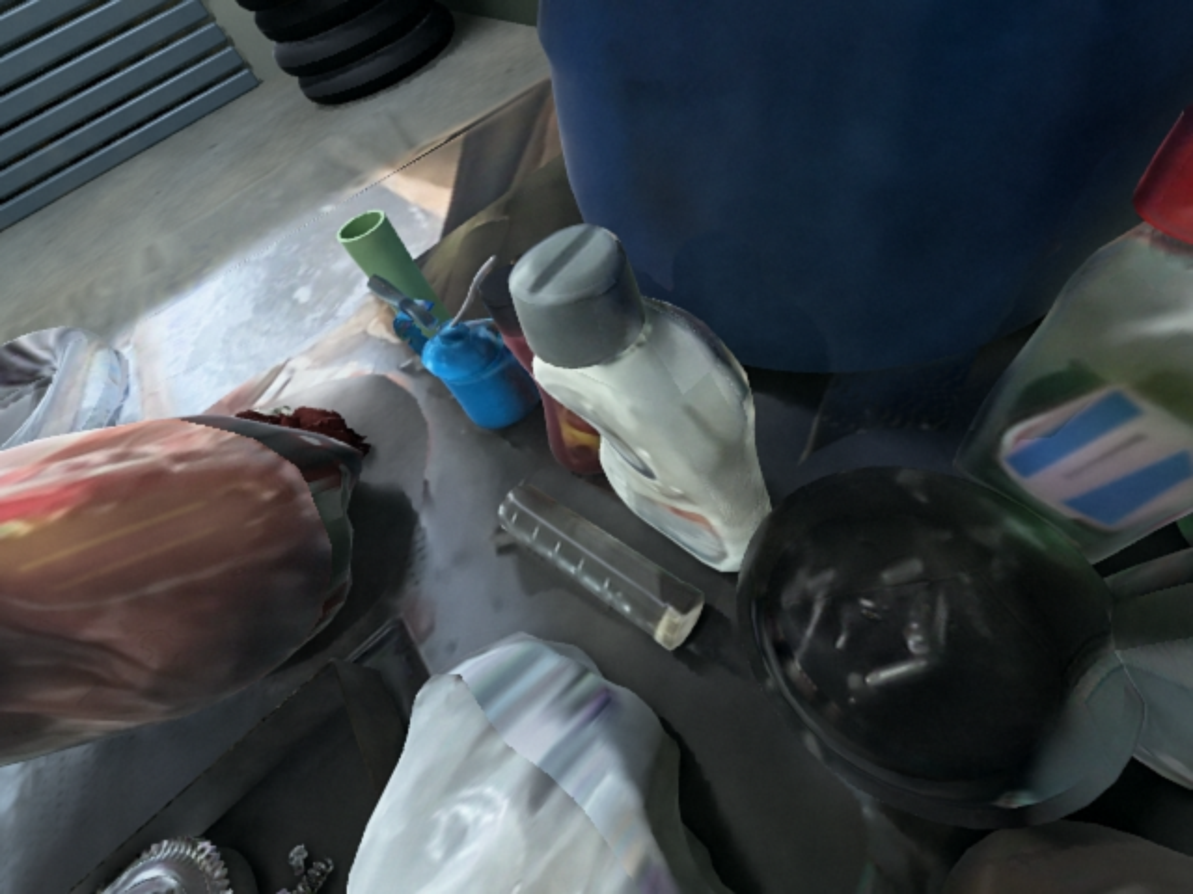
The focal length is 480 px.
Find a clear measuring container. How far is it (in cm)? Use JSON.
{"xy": [621, 576], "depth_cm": 30.3}
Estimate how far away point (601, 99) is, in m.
0.27
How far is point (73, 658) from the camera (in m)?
0.26
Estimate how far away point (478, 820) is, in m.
0.19
